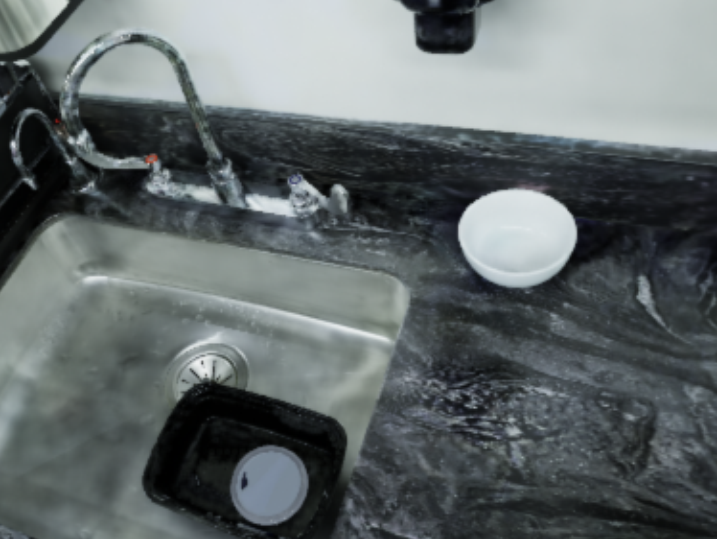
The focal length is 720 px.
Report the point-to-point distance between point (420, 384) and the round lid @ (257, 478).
approximately 240 mm
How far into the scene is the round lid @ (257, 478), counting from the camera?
approximately 841 mm
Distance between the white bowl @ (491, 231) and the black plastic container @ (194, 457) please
approximately 445 mm
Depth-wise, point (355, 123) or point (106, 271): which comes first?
point (355, 123)
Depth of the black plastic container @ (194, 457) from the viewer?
approximately 876 mm
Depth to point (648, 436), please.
approximately 689 mm
